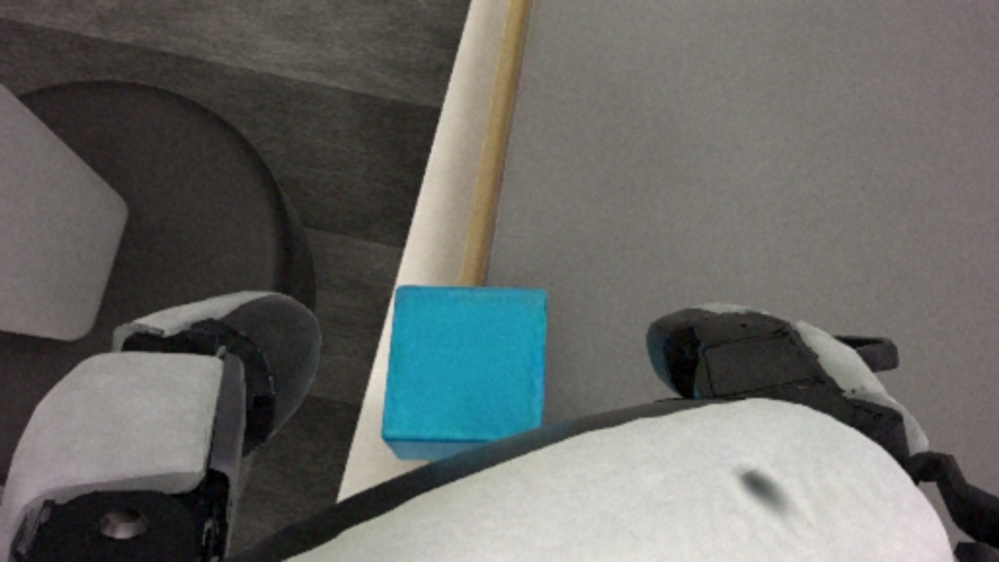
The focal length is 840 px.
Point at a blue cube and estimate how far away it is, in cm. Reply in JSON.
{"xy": [449, 381], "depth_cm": 20.5}
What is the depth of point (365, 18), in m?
1.20
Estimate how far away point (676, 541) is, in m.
0.07
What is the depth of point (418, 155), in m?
1.13
